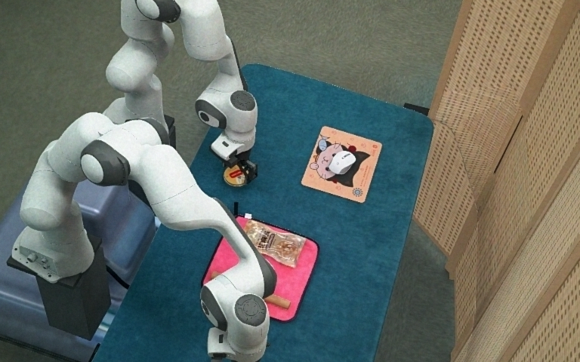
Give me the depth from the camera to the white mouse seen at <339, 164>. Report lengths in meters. Around 2.62 m.
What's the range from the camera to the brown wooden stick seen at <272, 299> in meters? Maybe 2.32 m.
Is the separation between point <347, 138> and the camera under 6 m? Yes
